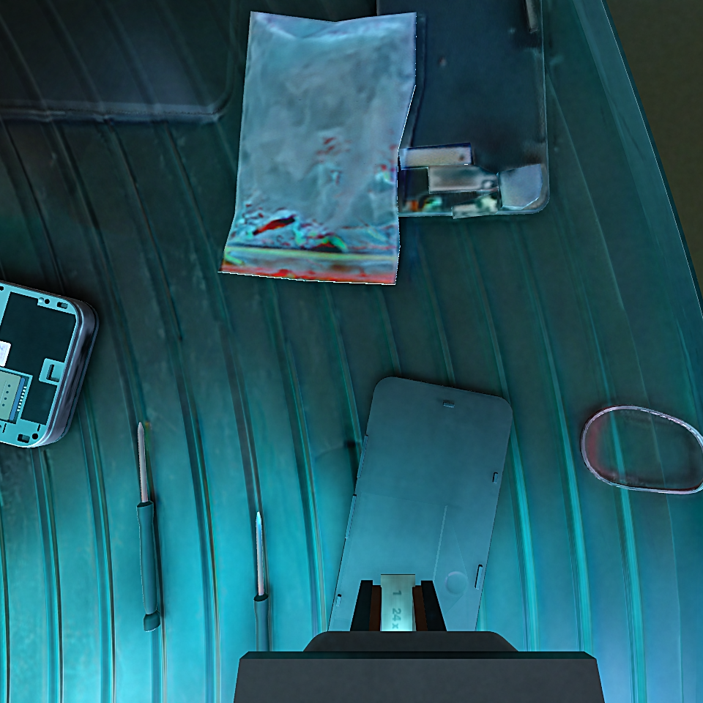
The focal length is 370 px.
The width across the clear zip bag works out to 0.065 metres.
In real life, the clear zip bag is about 0.104 metres long.
A string stretched from the screwdriver near x=261, y=620 to the rubber band near x=582, y=444 would measure 0.143 metres.
